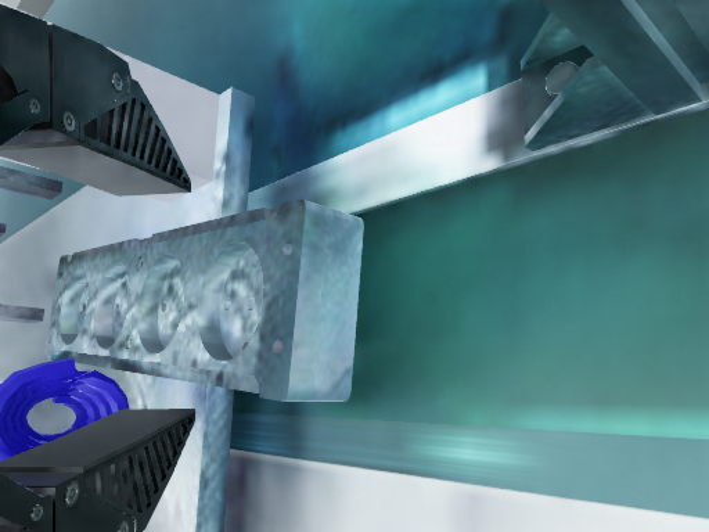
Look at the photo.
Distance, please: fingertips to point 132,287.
26 millimetres
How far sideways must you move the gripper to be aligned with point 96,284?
52 millimetres to the left
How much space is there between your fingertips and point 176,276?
12 millimetres
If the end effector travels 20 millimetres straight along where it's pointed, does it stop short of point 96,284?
Yes
